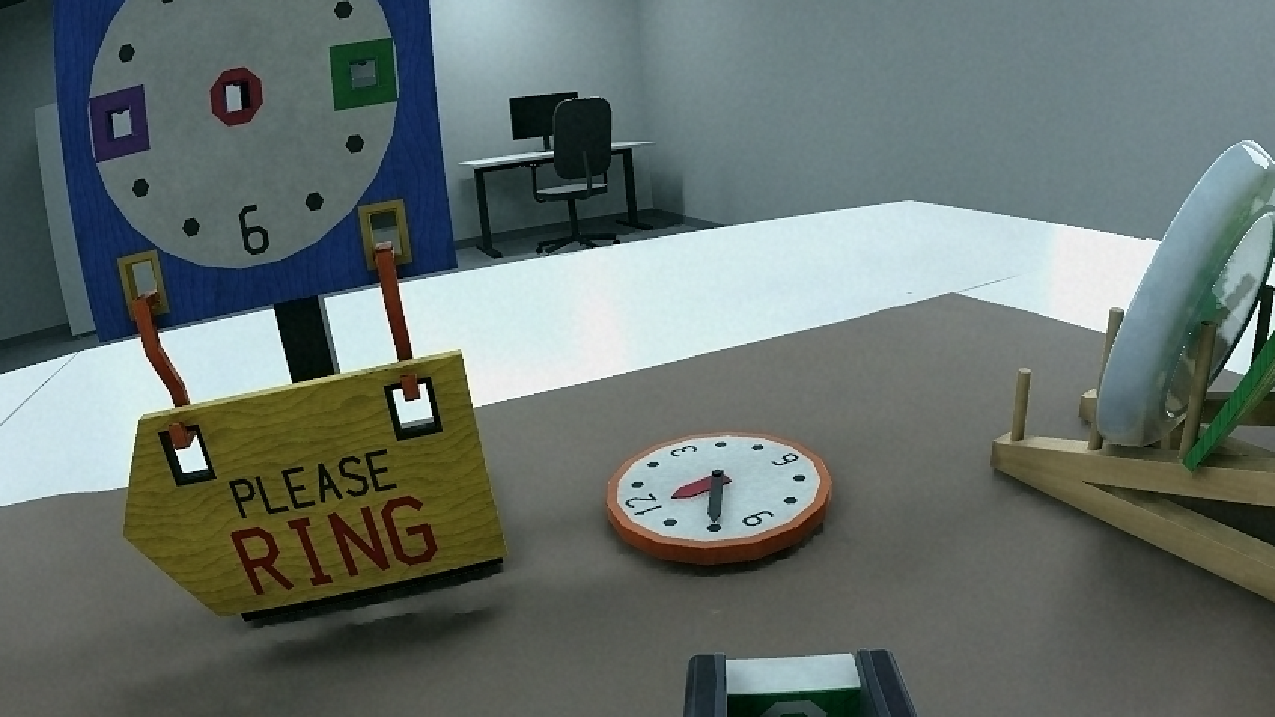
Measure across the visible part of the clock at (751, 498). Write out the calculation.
Actual size ≈ 12.5 cm
Edges: (607, 498), (830, 498)
Size in the image = 830 − 607 = 223 px
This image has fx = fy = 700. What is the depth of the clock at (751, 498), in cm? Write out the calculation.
Distance = focal length × actual size ÷ size in the image = 700 × 12.5 ÷ 223 = 39.2 cm
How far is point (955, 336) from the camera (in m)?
0.646
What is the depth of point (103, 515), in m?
0.357
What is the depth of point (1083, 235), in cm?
109.0
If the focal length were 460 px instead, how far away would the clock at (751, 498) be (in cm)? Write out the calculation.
Distance = focal length × actual size ÷ size in the image = 460 × 12.5 ÷ 223 = 25.8 cm
